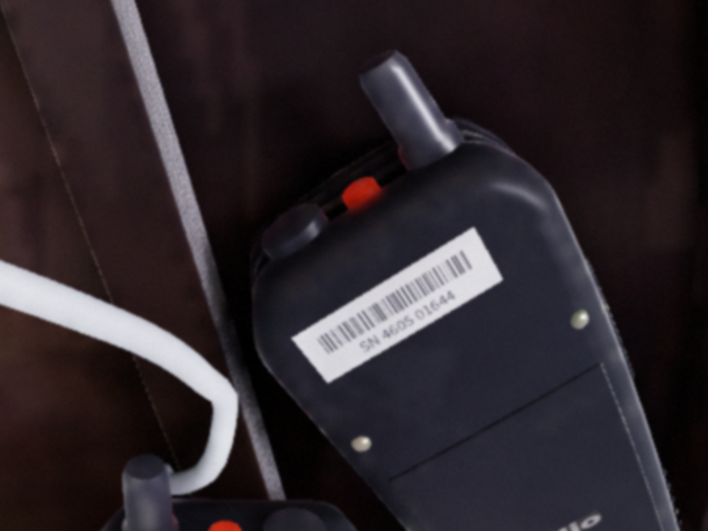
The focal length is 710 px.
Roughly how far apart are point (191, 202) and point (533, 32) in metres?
0.07

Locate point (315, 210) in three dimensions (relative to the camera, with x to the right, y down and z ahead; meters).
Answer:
(-0.006, -0.009, 0.111)

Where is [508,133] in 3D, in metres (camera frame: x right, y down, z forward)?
(0.029, -0.025, 0.128)

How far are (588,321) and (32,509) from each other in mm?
133

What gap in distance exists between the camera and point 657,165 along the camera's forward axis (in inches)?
5.31

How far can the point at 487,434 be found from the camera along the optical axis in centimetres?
12.0

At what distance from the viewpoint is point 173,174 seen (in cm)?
10.7

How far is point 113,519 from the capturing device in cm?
12.0

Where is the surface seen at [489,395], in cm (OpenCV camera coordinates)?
(2.3, 2.1, 11.7)

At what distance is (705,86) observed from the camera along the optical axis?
12.6 cm

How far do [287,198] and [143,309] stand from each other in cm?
3.4

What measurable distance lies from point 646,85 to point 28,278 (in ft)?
0.38

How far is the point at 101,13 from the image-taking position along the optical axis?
0.09 metres

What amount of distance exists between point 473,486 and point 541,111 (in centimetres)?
7.0

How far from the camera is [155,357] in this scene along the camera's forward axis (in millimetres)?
82

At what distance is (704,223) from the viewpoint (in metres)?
0.14

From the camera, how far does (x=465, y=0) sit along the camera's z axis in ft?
0.38

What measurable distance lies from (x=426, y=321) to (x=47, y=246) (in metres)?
0.07
